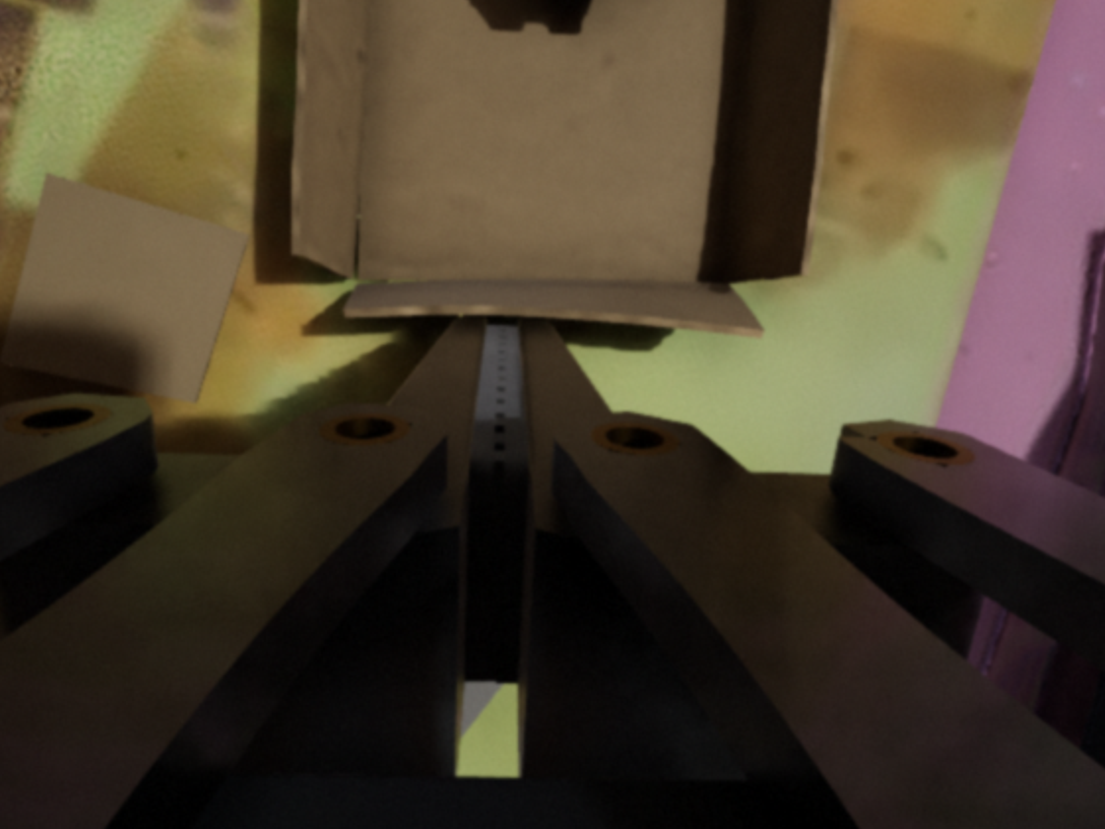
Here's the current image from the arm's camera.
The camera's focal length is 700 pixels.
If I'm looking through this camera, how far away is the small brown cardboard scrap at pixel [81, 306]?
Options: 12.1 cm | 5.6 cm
12.1 cm
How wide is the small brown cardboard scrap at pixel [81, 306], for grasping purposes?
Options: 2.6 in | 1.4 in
1.4 in
